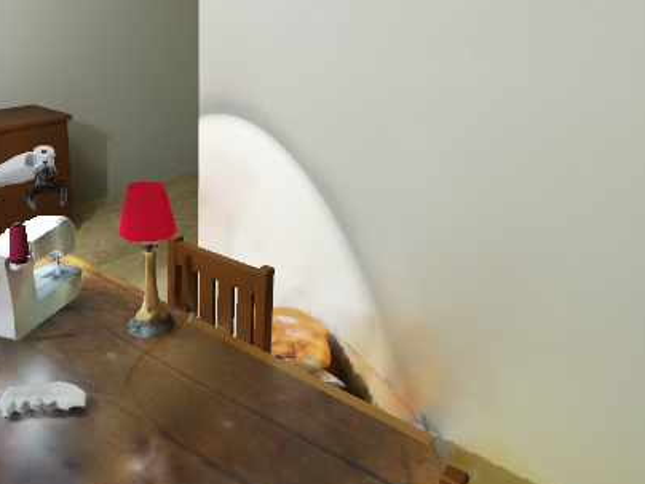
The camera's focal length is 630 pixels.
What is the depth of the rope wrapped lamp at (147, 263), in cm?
192.2
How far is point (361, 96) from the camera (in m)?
2.183
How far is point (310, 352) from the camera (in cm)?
228.4
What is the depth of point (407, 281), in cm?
220.1
